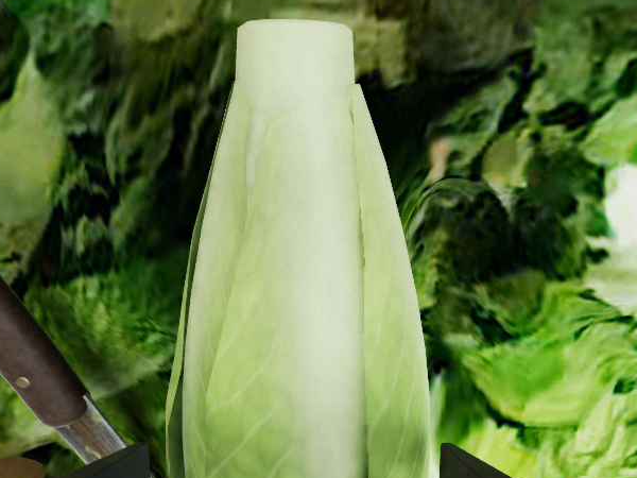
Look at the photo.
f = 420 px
[request] Given pixel 384,166 and pixel 149,283, return the one farther from the camera.
[reply] pixel 149,283
[request] Tell me the distance between the camera and pixel 30,414. Give it in centimetres.
[reply] 19.5
[request] does the camera sit more than 14 centimetres from pixel 270,240
[reply] No
[request] Which one is closer to the lens, pixel 420,295 or pixel 580,363, in this image?
[reply] pixel 580,363
[request] distance from camera to pixel 256,451 (centimetres)?
[reply] 10.1
